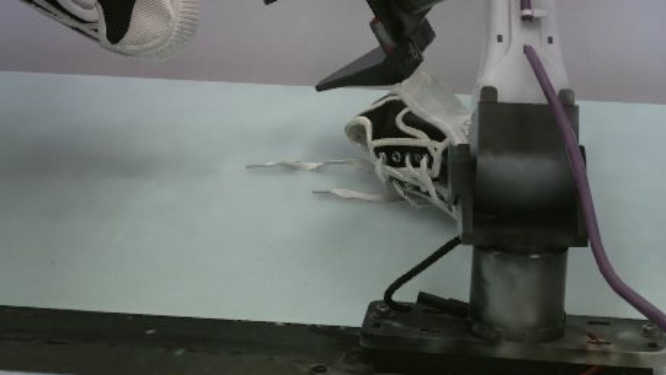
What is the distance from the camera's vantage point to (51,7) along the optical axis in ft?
5.330

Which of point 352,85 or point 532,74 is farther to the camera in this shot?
point 352,85

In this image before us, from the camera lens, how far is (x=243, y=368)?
1.273 metres

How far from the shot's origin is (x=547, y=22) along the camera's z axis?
1.272 m

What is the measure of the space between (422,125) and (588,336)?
346mm

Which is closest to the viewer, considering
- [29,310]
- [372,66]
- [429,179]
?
[29,310]

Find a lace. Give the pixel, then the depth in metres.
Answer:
(388, 198), 1.642 metres

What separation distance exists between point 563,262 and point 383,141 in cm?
37.1

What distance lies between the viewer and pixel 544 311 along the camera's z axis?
125.2cm

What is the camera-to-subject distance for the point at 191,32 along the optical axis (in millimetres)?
1631

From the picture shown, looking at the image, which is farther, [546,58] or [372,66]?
[372,66]

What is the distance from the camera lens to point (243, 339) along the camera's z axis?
1.322 meters

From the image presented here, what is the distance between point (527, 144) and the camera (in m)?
1.243

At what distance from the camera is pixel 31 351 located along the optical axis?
129.4 centimetres

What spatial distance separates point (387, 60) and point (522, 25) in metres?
0.429

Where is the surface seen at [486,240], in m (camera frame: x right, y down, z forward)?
(0.099, 0.034, 1.244)

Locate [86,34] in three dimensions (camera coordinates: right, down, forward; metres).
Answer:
(-0.209, -0.130, 1.635)
